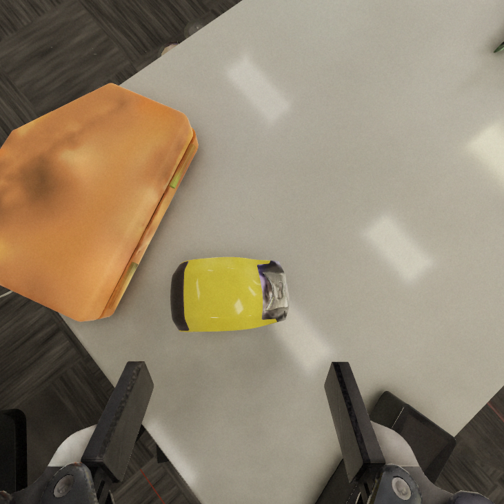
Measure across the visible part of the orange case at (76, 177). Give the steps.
Physical size ≈ 18.4 cm
Edge pixels: (18, 293), (123, 87)
Apparent size = √((123 - 18)² + (293 - 87)²) = 231 px
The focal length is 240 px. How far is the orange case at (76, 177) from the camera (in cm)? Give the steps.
Distance = focal length × physical size / apparent size = 240 × 18.4 / 231 = 19.1 cm
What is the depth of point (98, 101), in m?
0.20
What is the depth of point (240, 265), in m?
0.14
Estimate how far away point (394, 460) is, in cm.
8.0
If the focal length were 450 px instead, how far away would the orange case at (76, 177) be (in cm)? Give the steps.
Distance = focal length × physical size / apparent size = 450 × 18.4 / 231 = 35.8 cm
